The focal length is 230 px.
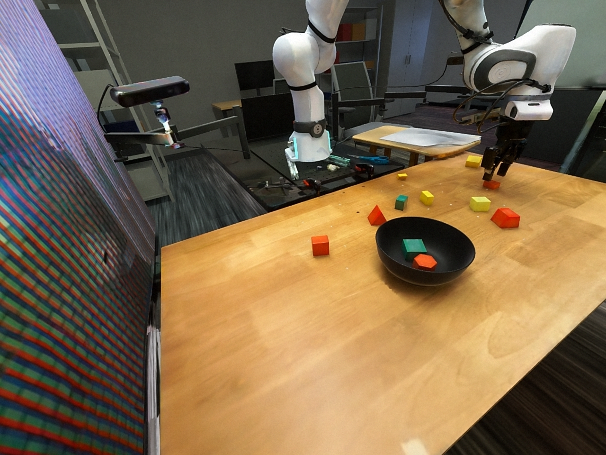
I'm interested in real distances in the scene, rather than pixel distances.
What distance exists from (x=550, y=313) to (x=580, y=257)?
19.5 centimetres

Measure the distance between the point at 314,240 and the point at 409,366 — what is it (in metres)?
0.282

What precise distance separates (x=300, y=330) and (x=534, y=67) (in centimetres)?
75.6

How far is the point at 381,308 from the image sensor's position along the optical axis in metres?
0.407

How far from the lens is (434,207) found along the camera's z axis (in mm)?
660

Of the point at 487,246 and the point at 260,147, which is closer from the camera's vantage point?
the point at 487,246

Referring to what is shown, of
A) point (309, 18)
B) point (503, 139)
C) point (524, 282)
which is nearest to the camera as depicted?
point (524, 282)

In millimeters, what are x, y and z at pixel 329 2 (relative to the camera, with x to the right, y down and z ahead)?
(69, -592, 614)

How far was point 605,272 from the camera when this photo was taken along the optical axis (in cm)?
42.9

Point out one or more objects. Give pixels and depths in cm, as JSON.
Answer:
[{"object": "black bowl", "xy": [436, 237], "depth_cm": 50.2}, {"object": "stool", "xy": [370, 138], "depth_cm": 119.3}, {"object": "green block", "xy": [414, 247], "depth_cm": 48.3}, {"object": "white flat sheet", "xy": [404, 135], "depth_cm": 116.2}]

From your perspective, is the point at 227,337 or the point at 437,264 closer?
the point at 227,337

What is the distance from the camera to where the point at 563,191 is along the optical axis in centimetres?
67.1

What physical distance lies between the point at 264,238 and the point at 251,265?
0.098m

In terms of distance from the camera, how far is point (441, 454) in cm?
25.4

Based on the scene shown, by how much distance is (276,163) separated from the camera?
103.7 cm

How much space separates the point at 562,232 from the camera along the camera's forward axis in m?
0.530

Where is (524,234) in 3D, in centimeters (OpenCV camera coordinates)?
(50.7, 1.7, 53.3)

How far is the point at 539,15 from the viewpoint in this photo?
1035 mm
